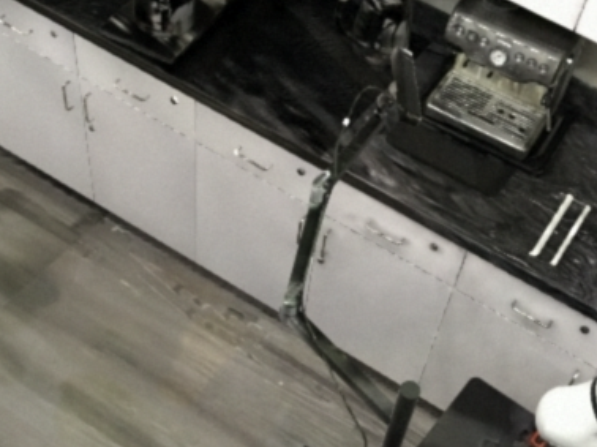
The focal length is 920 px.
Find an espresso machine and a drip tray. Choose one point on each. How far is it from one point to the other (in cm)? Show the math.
Espresso machine: pixel (496, 48), depth ≈ 219.7 cm
Drip tray: pixel (496, 139), depth ≈ 235.6 cm
Offset across the image ≈ 20.4 cm
Depth offset = 235.6 − 219.7 = 15.9 cm
Distance = √(offset across the image² + depth offset²) = √(20.4² + 15.9²) = 25.9 cm
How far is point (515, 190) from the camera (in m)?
2.343
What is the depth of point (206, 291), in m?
3.020
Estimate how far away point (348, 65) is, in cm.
253.7
